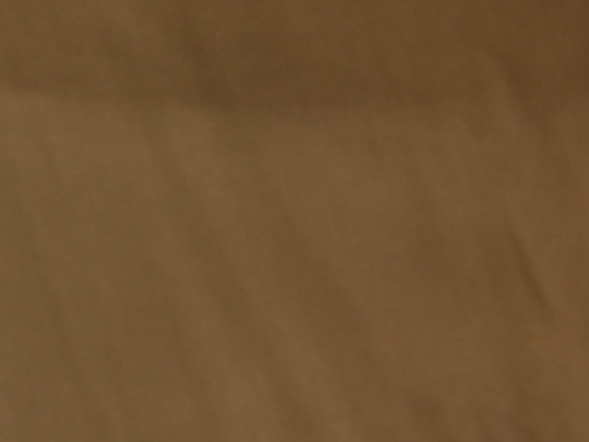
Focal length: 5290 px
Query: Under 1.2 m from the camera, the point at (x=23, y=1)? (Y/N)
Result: Y
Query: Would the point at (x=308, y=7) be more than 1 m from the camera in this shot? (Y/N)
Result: N
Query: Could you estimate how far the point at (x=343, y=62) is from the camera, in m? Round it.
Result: 0.75
